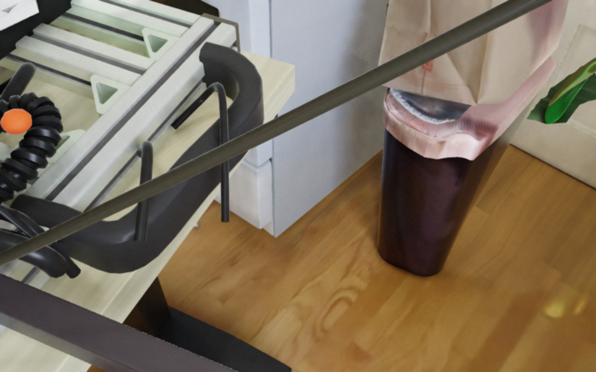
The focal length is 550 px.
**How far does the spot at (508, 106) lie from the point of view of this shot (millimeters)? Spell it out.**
one thousand nine millimetres

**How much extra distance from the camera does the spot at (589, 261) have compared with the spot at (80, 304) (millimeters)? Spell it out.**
one thousand twenty millimetres

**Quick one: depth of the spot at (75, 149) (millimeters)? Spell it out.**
four hundred eight millimetres

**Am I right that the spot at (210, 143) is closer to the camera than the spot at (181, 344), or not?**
yes

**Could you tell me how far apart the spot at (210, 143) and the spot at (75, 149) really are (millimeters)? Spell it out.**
one hundred millimetres

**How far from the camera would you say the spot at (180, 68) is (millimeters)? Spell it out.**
four hundred sixty-nine millimetres

